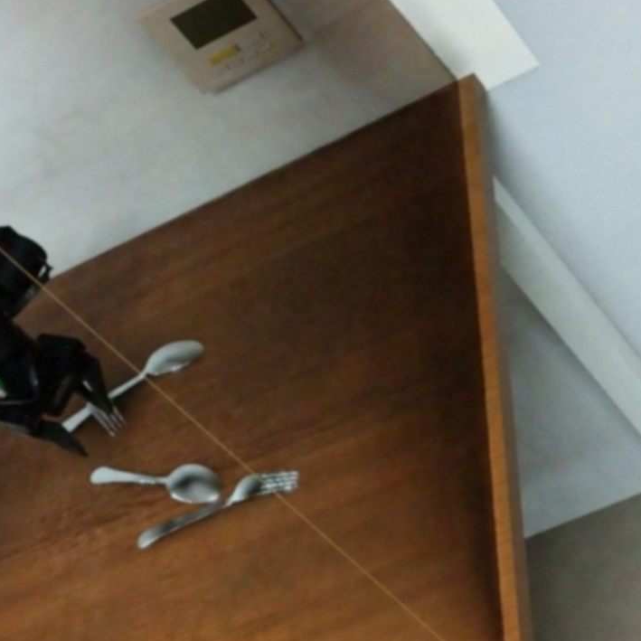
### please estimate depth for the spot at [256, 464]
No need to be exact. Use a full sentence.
Relative to the camera, the spot at [256, 464] sits at a depth of 7 feet.

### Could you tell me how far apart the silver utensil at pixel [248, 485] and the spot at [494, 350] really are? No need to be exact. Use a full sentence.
distance from the silver utensil at pixel [248, 485] to the spot at [494, 350] is roughly 1 foot

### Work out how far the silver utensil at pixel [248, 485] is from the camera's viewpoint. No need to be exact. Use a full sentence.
The silver utensil at pixel [248, 485] lies at roughly 7 feet from the camera.

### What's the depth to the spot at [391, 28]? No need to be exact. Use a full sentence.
The depth of the spot at [391, 28] is 8 feet.

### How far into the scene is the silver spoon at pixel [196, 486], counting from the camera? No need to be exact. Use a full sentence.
Looking through the camera, the silver spoon at pixel [196, 486] is about 7 feet away.

